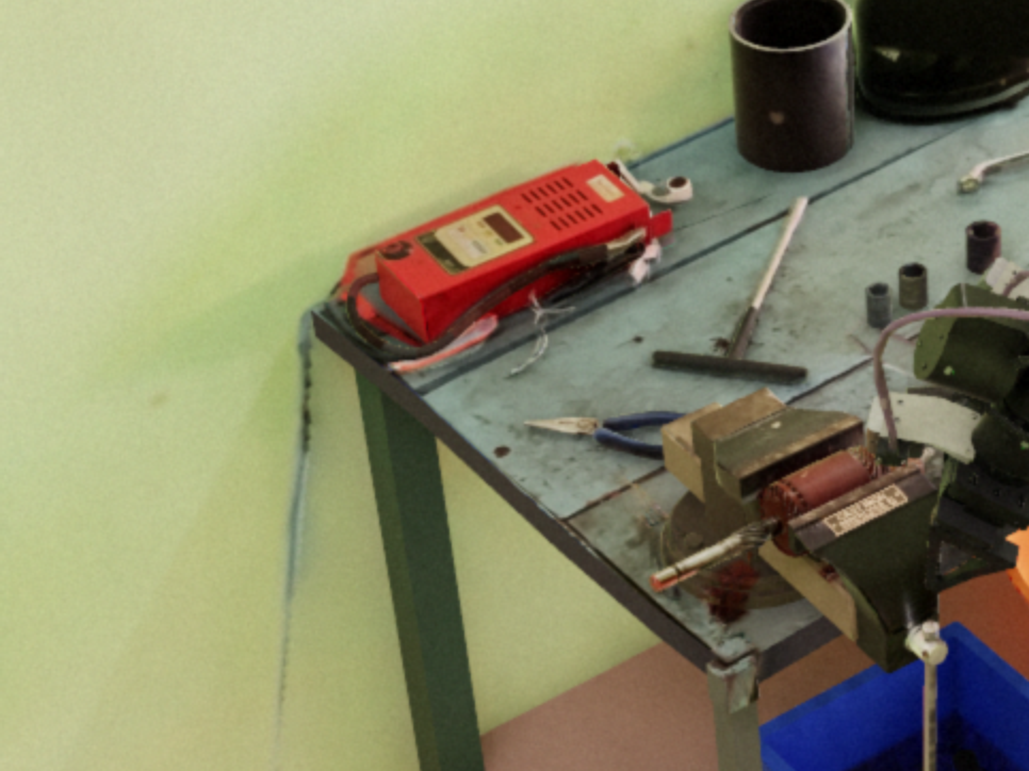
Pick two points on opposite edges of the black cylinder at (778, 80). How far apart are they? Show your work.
Physical size ≈ 12.5 cm
Edges: (730, 82), (853, 77)
Size in the image = √((853 - 730)² + (82 - 77)²) = 123 px
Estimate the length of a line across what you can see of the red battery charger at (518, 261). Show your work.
Physical size ≈ 27.2 cm
Edges: (395, 313), (649, 206)
Size in the image = √((649 - 395)² + (313 - 206)²) = 276 px
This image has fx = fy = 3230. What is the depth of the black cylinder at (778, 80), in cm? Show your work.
Distance from the camera = focal length × physical size / size in the image = 3230 × 12.5 / 123 = 328.3 cm
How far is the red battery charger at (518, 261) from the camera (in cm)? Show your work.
Distance from the camera = focal length × physical size / size in the image = 3230 × 27.2 / 276 = 318.3 cm
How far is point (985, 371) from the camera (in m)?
2.227
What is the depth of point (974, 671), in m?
3.451
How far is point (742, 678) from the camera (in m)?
2.734
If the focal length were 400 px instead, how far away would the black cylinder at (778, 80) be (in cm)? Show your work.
Distance from the camera = focal length × physical size / size in the image = 400 × 12.5 / 123 = 40.7 cm
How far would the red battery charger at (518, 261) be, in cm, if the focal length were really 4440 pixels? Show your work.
Distance from the camera = focal length × physical size / size in the image = 4440 × 27.2 / 276 = 437.6 cm
